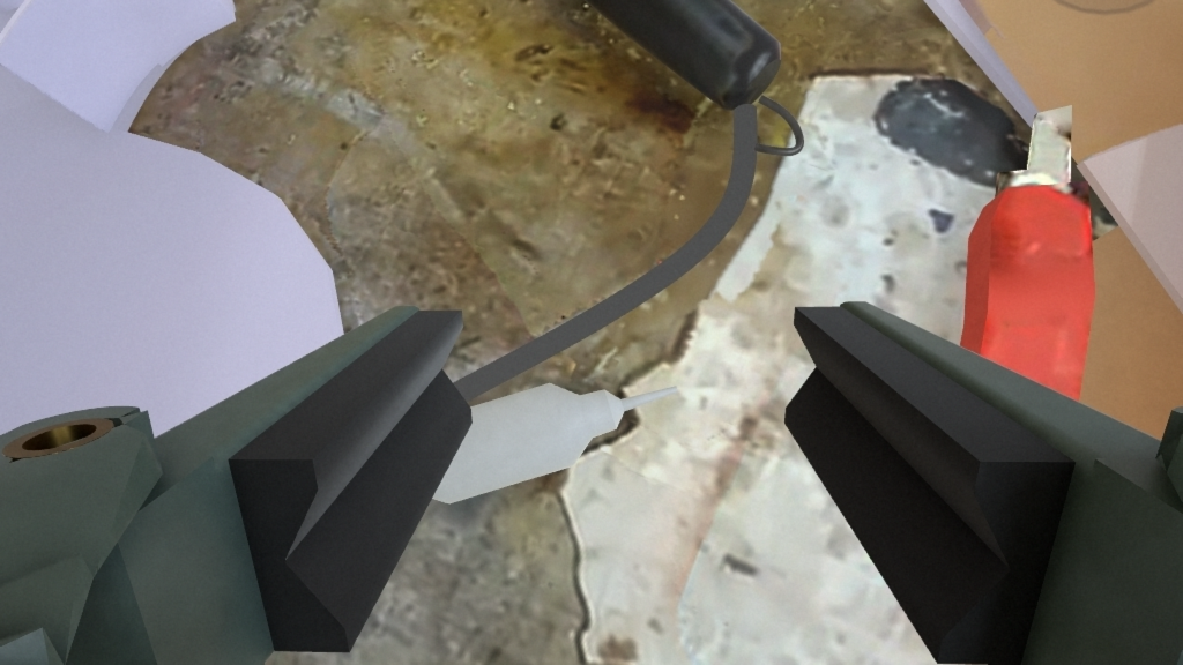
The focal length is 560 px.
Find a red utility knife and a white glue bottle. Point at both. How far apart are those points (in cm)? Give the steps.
Red utility knife: pixel (1021, 258), depth ≈ 17.6 cm
White glue bottle: pixel (542, 416), depth ≈ 16.4 cm
Offset in the image plane ≈ 15.7 cm
Depth offset = 17.6 − 16.4 = 1.2 cm
Straight-line distance = √(offset in the image plane² + depth offset²) = √(15.7² + 1.2²) = 15.7 cm
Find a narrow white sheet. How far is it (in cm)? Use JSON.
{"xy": [1016, 96], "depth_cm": 20.3}
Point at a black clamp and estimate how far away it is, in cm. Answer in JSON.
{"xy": [697, 40], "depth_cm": 19.2}
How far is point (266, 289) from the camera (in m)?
0.204
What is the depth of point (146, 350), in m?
0.201
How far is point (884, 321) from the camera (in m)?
0.080
